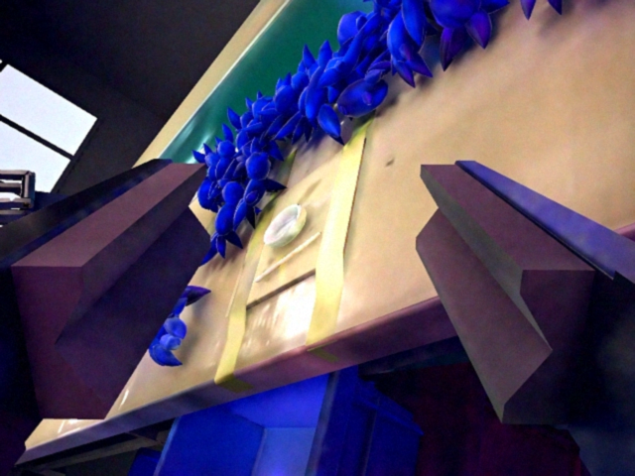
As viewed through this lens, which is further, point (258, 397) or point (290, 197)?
point (258, 397)

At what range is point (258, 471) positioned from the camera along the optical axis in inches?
37.28

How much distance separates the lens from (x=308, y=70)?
448mm

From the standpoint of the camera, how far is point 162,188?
3.52 inches

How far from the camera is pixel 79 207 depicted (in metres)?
0.074

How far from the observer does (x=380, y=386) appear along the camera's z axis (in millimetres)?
806

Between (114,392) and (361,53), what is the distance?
36.0 cm

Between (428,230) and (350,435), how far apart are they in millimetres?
559

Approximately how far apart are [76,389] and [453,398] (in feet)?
2.231

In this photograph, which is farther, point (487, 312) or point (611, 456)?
point (487, 312)

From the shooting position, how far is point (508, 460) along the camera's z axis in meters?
0.707

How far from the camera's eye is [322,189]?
0.384m

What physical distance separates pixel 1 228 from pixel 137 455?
1620mm

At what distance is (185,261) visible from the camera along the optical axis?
0.326ft

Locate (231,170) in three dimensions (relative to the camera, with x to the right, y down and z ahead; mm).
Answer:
(-86, -68, 523)

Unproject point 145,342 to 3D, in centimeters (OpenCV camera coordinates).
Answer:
(-2.5, 1.5, 7.5)

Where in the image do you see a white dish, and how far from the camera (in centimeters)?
(288,219), 39.9 centimeters

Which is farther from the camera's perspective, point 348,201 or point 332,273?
point 348,201
